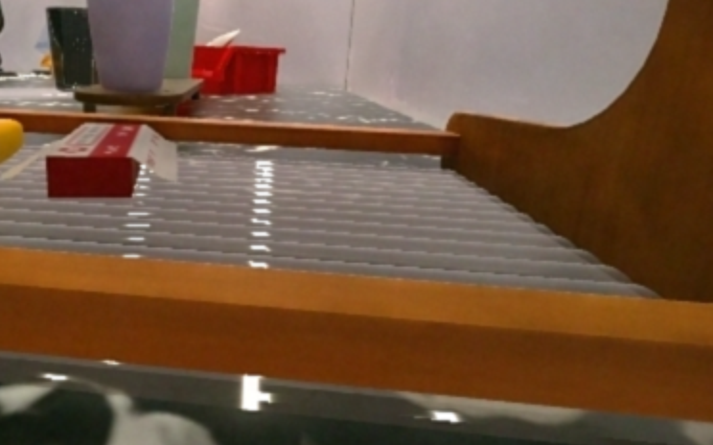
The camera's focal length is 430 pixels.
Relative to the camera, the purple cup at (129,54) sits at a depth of 11.6 inches.
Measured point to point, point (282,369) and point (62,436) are 1.6 inches apart.
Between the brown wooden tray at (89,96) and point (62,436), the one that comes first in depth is point (62,436).
